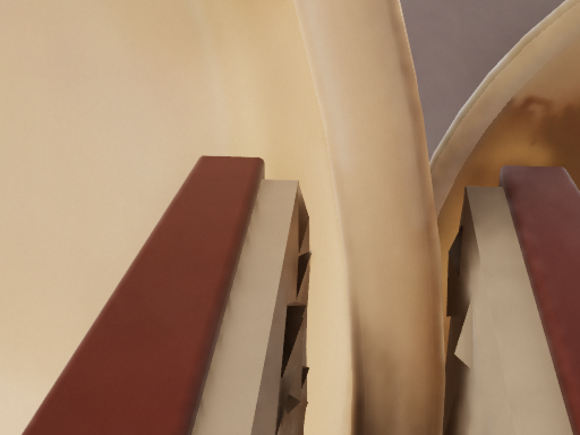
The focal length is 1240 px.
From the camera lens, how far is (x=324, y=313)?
0.089m

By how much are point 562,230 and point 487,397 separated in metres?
0.013

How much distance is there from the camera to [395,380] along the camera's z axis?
56 millimetres

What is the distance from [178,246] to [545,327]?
0.017 m

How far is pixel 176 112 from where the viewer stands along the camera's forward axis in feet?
0.355

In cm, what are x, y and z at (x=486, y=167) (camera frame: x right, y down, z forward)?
(2.5, -0.6, 15.7)

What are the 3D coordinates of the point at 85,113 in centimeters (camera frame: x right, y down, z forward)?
(-1.8, -0.9, 11.3)

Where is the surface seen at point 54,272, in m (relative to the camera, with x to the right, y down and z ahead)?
(-0.023, 0.005, 0.121)

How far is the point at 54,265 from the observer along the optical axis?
121 millimetres

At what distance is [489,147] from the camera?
15.4 cm

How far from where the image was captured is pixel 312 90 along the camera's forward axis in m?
0.087

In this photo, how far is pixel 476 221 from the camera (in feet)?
0.197

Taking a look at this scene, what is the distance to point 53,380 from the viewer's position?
0.125m

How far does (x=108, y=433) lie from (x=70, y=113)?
0.255 feet

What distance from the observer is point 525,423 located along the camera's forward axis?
0.042m

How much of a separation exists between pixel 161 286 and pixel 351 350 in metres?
0.011
